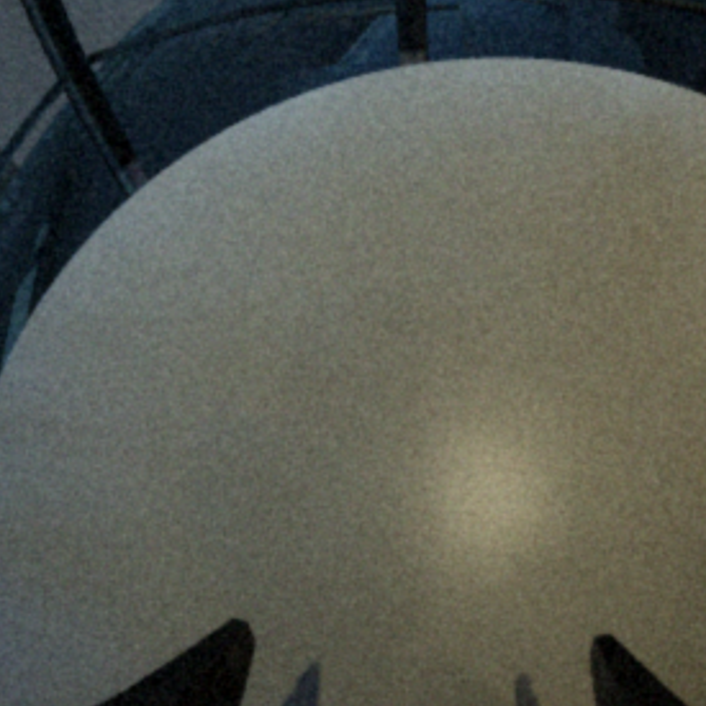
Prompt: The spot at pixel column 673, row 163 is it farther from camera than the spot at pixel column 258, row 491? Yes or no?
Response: Yes

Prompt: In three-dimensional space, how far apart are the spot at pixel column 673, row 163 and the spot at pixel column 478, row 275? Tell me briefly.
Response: roughly 0.21 m

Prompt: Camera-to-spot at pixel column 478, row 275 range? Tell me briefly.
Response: Somewhere near 0.29 m.

